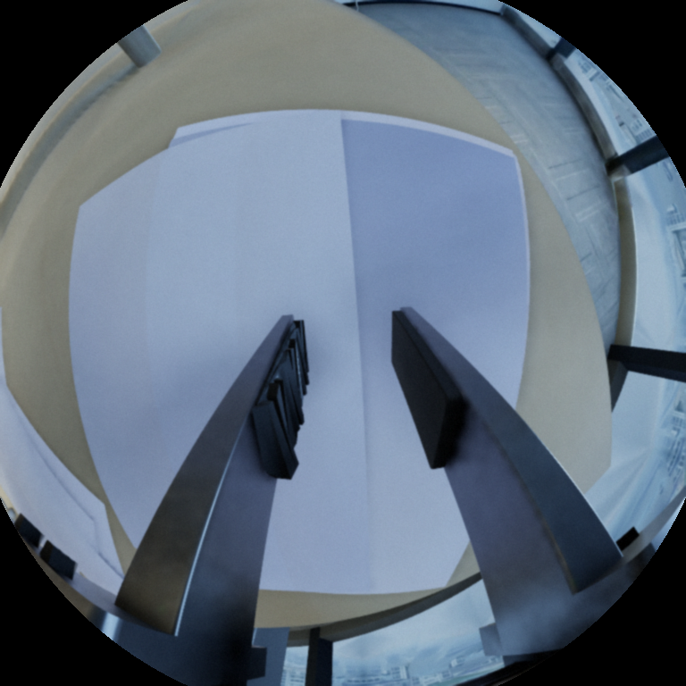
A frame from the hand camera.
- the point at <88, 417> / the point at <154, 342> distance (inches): 4
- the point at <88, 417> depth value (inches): 5
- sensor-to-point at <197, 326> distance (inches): 4
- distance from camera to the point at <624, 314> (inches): 32
